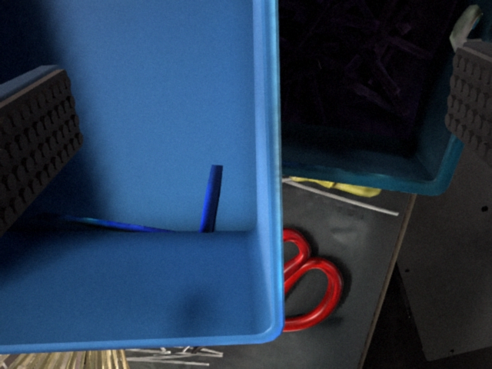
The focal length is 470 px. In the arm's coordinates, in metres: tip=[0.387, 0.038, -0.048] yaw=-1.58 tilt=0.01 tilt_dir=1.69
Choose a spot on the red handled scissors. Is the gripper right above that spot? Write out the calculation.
Red handled scissors: pixel (297, 268)
Going straight down, the gripper lands at: (259, 69)
Error right in the image ≈ 0.023 m
Error up in the image ≈ -0.219 m
Image right, in the arm's axes = (cos(yaw), sin(yaw)) = (cos(-1.58), sin(-1.58)) = (-0.009, -1.000)
Image up, in the arm's axes = (-sin(yaw), cos(yaw)) = (1.000, -0.009)
Move = error right × image right + error up × image up = 0.023 × (-0.009, -1.000) + (-0.219) × (1.000, -0.009) = (-0.219, -0.021) m
Target = tip + move = (0.387, 0.038) + (-0.219, -0.021) = (0.168, 0.017) m
Distance to move = √((-0.219)² + (-0.021)²) = 0.220 m
Lined up (within 0.02 m)? 0.220 ≥ 0.02, so no
